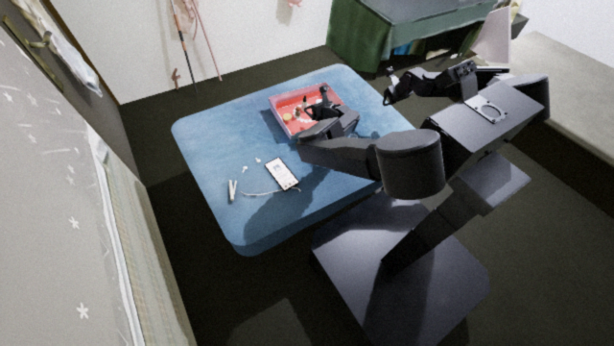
Between point (382, 266) and point (442, 127), the one more in the foreground is point (442, 127).
The estimated depth of the phone at (288, 182) from the camera is 40.0 inches.
Straight-line distance, point (351, 274) to the phone at (288, 182): 18.5 inches.
Point (316, 242) lies at roughly 44.5 inches from the camera.
Measured in 3D, the distance from point (316, 242) to point (442, 127) is 30.7 inches.
Taking depth into account, point (382, 266) and point (395, 345) are 11.0 inches apart.
The estimated depth of point (341, 290) from the camera is 40.3 inches.
Looking through the camera, point (395, 345) is about 36.5 inches away.
